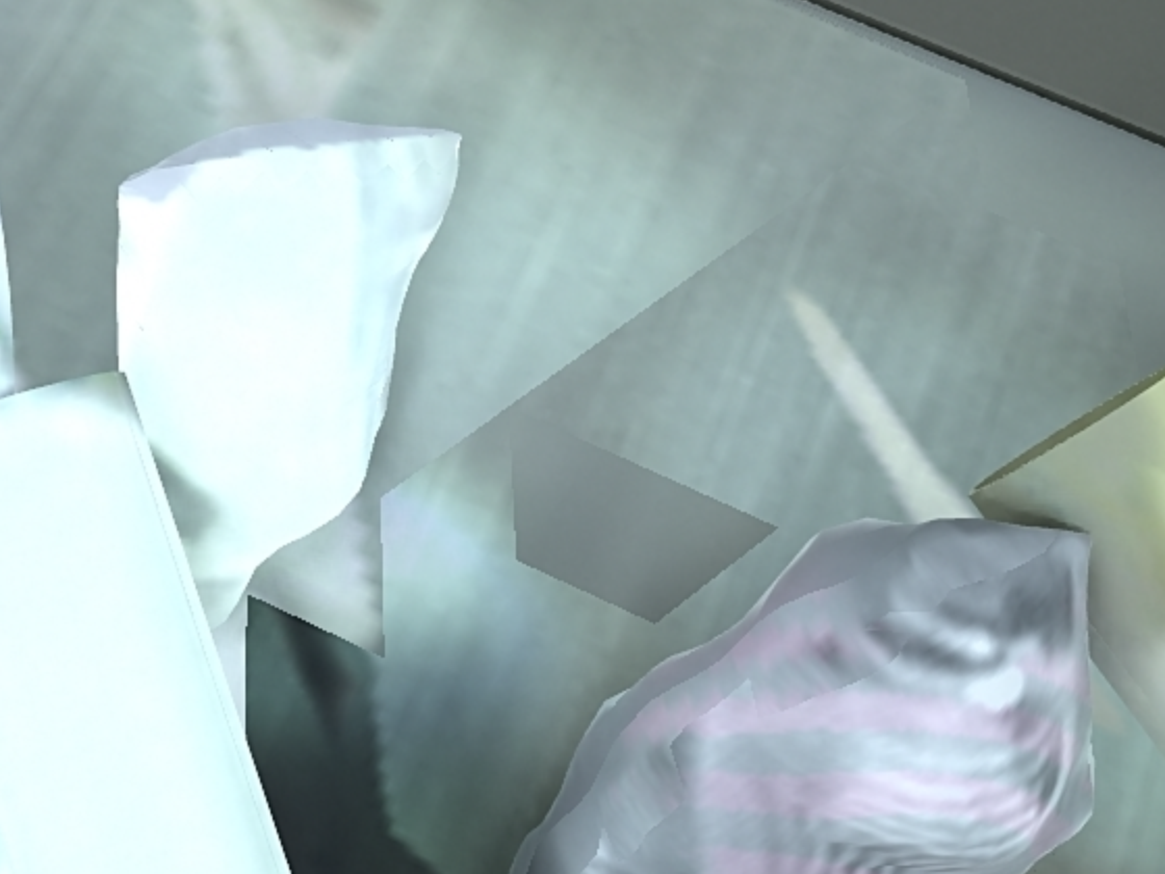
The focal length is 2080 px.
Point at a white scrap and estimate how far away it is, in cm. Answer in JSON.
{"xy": [283, 219], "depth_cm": 46.3}
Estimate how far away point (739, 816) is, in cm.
43.6
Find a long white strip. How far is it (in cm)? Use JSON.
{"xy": [161, 827], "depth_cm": 42.3}
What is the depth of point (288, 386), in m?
0.477
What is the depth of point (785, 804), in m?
0.437
